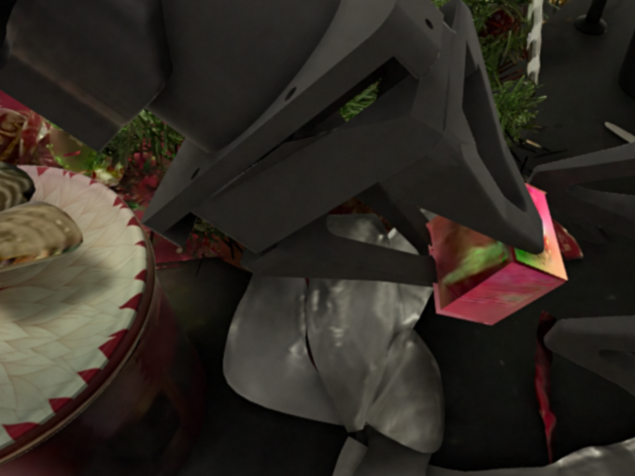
Could you estimate how far the silver ribbon bow near (387, 402) is from the camera, in inches?

About 14.8 inches

I want the one farther from the camera, the point at (350, 469) or the point at (466, 141).

The point at (350, 469)

Tell me the distance from the viewpoint to the point at (274, 271). Report lengths in inches.

About 6.7 inches

Need depth of the point at (297, 351) from the camera. Report lengths in inches.

About 15.9 inches

Distance between the silver ribbon bow near (387, 402) and the point at (265, 75) please
Report lengths in inches.

About 11.7 inches

